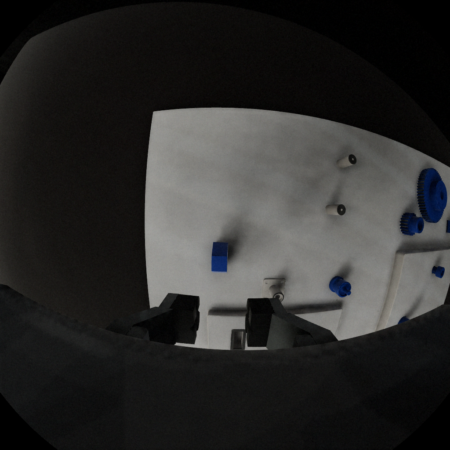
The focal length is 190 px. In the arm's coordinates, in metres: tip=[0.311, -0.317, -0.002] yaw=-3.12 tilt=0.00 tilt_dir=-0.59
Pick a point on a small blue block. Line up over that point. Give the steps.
Small blue block: at (221, 251)
Where the gripper would land: (224, 273)
Offset right in the image ≈ -0.003 m
Offset up in the image ≈ 0.021 m
Image right, in the arm's axes = (cos(yaw), sin(yaw)) = (cos(-3.12), sin(-3.12)) = (-1.000, -0.022)
Image up, in the arm's axes = (-sin(yaw), cos(yaw)) = (0.022, -1.000)
Move = offset right × image right + offset up × image up = -0.003 × (-1.000, -0.022) + 0.021 × (0.022, -1.000) = (0.003, -0.021) m
Target = tip + move = (0.311, -0.317) + (0.003, -0.021) = (0.314, -0.338) m
Length of the move = √(0.003² + (-0.021)²) = 0.021 m
Lined up before the move (within 0.02 m)? 0.021 ≥ 0.02, so no
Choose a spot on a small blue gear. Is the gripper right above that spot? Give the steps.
Small blue gear: at (407, 226)
Where the gripper would land: (224, 273)
Offset right in the image ≈ 0.171 m
Offset up in the image ≈ 0.043 m
Image right, in the arm's axes = (cos(yaw), sin(yaw)) = (cos(-3.12), sin(-3.12)) = (-1.000, -0.022)
Image up, in the arm's axes = (-sin(yaw), cos(yaw)) = (0.022, -1.000)
Move = offset right × image right + offset up × image up = 0.171 × (-1.000, -0.022) + 0.043 × (0.022, -1.000) = (-0.170, -0.047) m
Target = tip + move = (0.311, -0.317) + (-0.170, -0.047) = (0.141, -0.364) m
Length of the move = √((-0.170)² + (-0.047)²) = 0.176 m
Lined up (within 0.02 m)? 0.176 ≥ 0.02, so no
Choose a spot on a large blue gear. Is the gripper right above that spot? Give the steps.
Large blue gear: at (437, 203)
Where the gripper would land: (224, 273)
Offset right in the image ≈ 0.222 m
Offset up in the image ≈ 0.070 m
Image right, in the arm's axes = (cos(yaw), sin(yaw)) = (cos(-3.12), sin(-3.12)) = (-1.000, -0.022)
Image up, in the arm's axes = (-sin(yaw), cos(yaw)) = (0.022, -1.000)
Move = offset right × image right + offset up × image up = 0.222 × (-1.000, -0.022) + 0.070 × (0.022, -1.000) = (-0.220, -0.075) m
Target = tip + move = (0.311, -0.317) + (-0.220, -0.075) = (0.091, -0.392) m
Length of the move = √((-0.220)² + (-0.075)²) = 0.232 m
Lined up (within 0.02 m)? 0.232 ≥ 0.02, so no
